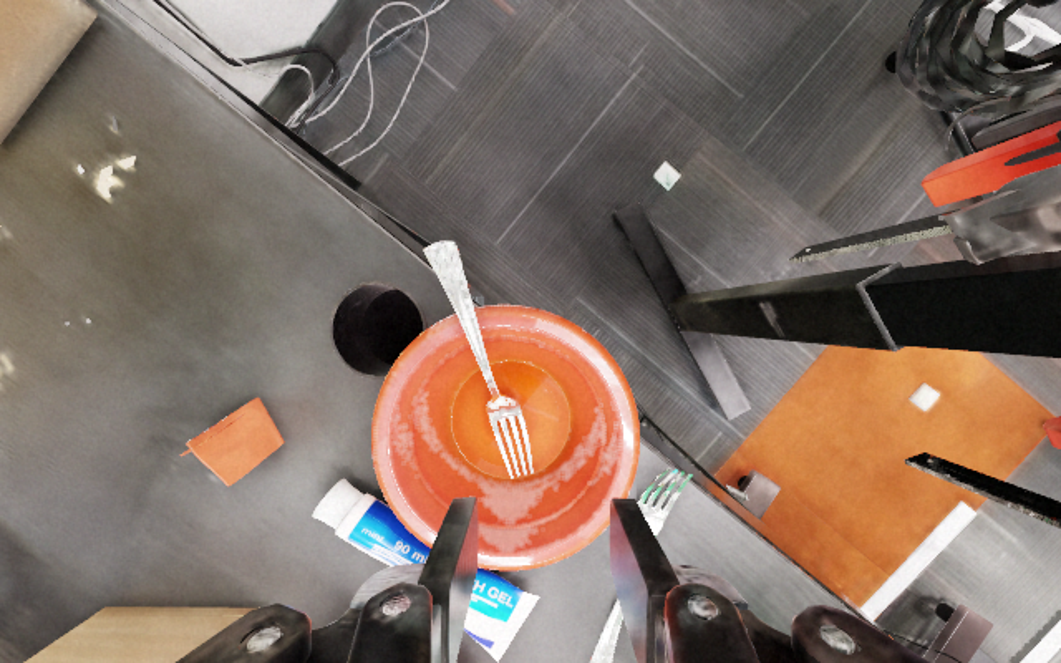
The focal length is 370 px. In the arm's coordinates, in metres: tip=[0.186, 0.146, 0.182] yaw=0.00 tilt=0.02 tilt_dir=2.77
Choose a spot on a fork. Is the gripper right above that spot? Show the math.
Fork: at (453, 271)
Spot straight below the gripper: (538, 393)
Gap right in the image: about -0.048 m
Gap up in the image: about 0.087 m
Image right, in the arm's axes = (cos(yaw), sin(yaw)) = (cos(0.00), sin(0.00)) = (1.000, 0.000)
Image up, in the arm's axes = (-sin(yaw), cos(yaw)) = (0.000, 1.000)
Move = gap right * image right + gap up * image up = -0.048 * (1.000, 0.000) + 0.087 * (0.000, 1.000) = (-0.048, 0.087) m
Target = tip + move = (0.186, 0.146) + (-0.048, 0.087) = (0.138, 0.233) m
Distance to move = sqrt((-0.048)^2 + 0.087^2) = 0.099 m
Lined up (within 0.02 m)? 0.099 >= 0.02, so no
